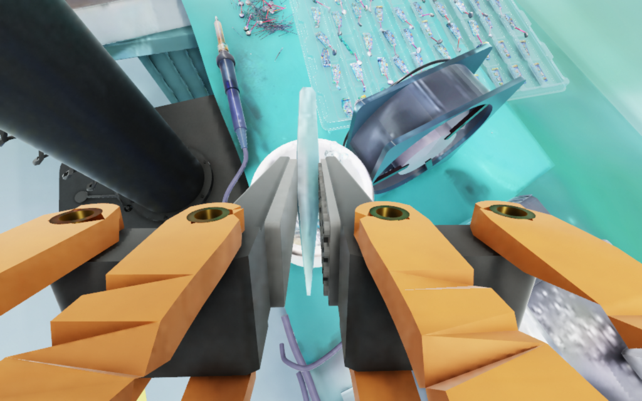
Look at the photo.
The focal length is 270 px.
depth order the spot at x=243, y=245 vs the tweezers near x=305, y=200 - farther:
the tweezers near x=305, y=200
Euclidean distance the spot at x=519, y=75 to the dark soldering iron near x=228, y=64:
35 centimetres
the dark soldering iron near x=228, y=64 camera distance:
30 centimetres
